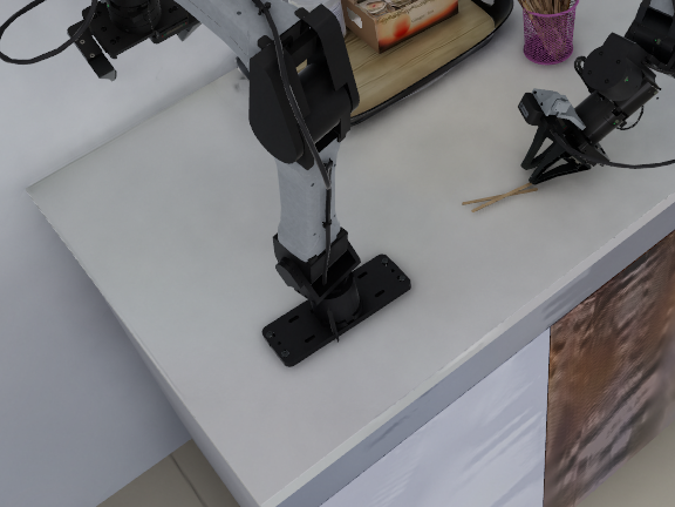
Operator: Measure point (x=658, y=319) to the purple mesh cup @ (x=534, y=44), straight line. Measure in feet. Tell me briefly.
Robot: ~1.7 ft
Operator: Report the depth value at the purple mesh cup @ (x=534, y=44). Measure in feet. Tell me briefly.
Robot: The purple mesh cup @ (x=534, y=44) sits about 4.7 ft away.
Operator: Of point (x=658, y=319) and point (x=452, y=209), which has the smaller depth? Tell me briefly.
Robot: Should be point (x=452, y=209).
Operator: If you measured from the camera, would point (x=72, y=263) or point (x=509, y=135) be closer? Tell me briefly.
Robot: Point (x=509, y=135), I think.
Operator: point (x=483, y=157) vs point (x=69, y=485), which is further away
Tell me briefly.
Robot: That's point (x=69, y=485).
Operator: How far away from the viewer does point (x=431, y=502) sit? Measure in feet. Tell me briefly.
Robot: 4.3 ft from the camera.
